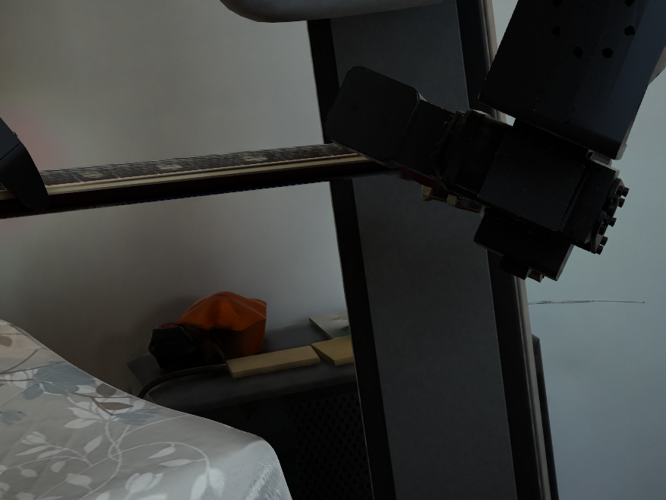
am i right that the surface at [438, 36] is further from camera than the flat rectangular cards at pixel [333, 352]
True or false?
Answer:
False.
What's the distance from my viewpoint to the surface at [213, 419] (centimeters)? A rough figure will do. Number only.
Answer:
209
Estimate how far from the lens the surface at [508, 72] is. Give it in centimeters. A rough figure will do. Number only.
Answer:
94
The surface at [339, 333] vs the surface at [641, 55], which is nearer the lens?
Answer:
surface at [641, 55]
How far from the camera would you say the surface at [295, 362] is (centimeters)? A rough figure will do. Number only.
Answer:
218
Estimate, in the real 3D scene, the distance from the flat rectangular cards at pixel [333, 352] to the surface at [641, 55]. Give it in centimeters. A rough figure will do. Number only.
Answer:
130
